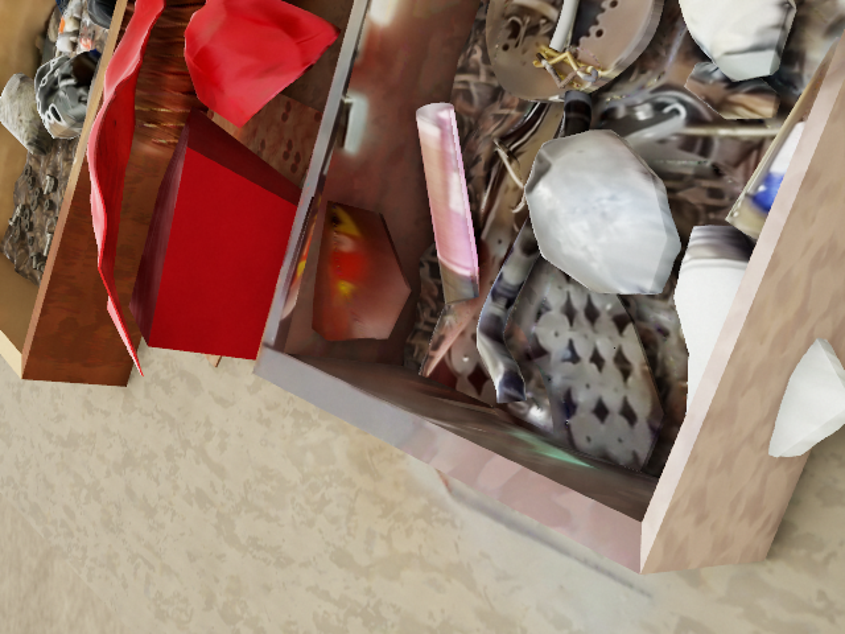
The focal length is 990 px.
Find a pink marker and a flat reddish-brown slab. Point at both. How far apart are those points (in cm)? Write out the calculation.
Pink marker: pixel (441, 190), depth ≈ 58.4 cm
Flat reddish-brown slab: pixel (372, 275), depth ≈ 57.7 cm
Gap across the image ≈ 6.4 cm
Depth gap = 58.4 − 57.7 = 0.7 cm
Distance = √(gap across the image² + depth gap²) = √(6.4² + 0.7²) = 6.4 cm
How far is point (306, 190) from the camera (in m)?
0.585
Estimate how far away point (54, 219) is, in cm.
104.3
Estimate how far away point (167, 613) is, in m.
0.844
